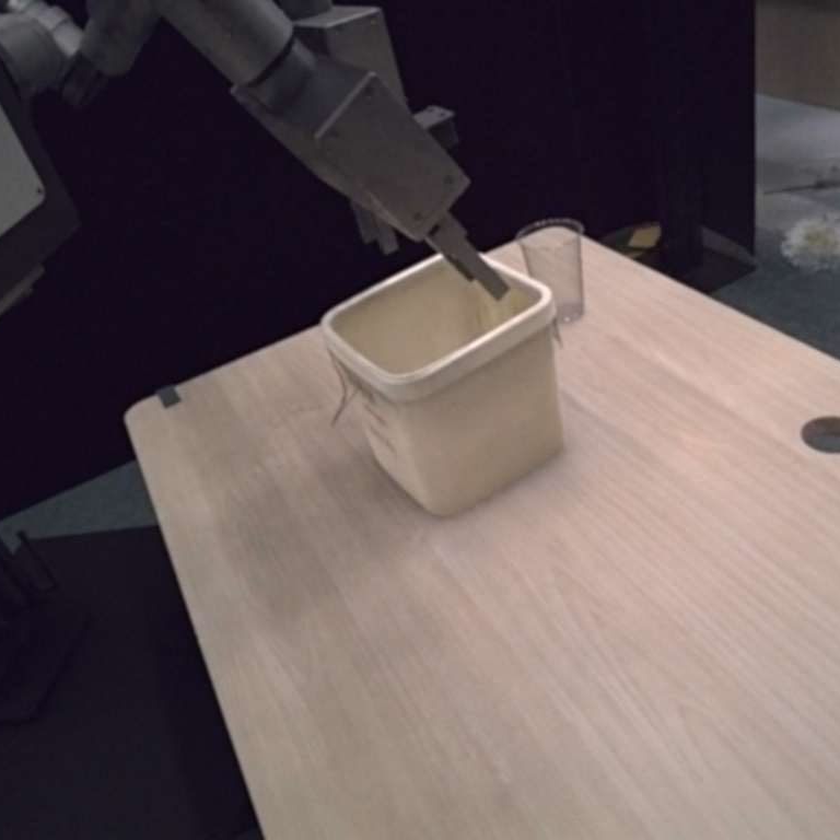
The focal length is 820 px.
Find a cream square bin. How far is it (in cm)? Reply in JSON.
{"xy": [470, 426], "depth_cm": 65.2}
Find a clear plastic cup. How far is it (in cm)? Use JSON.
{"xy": [558, 242], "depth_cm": 90.5}
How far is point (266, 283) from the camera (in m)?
1.951
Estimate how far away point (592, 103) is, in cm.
208.2
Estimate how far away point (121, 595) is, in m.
1.130
